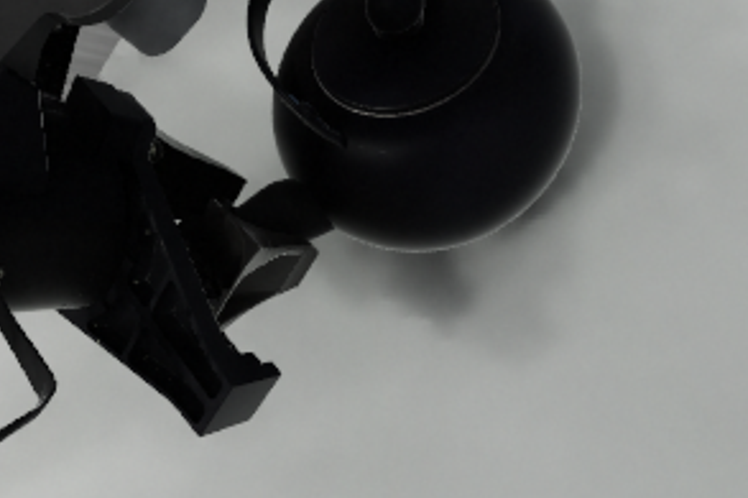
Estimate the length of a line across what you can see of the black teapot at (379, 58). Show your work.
True size ≈ 13.4 cm
Edges: (247, 40), (581, 87)
Apparent size = √((581 − 247)² + (87 − 40)²) = 337 px
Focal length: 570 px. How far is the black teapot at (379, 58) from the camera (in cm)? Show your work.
Depth = focal length × true size ÷ apparent size = 570 × 13.4 ÷ 337 = 22.7 cm
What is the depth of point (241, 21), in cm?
37.5
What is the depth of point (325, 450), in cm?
26.1
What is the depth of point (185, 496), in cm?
27.3
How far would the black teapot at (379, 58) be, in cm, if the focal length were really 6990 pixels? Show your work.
Depth = focal length × true size ÷ apparent size = 6990 × 13.4 ÷ 337 = 277.9 cm
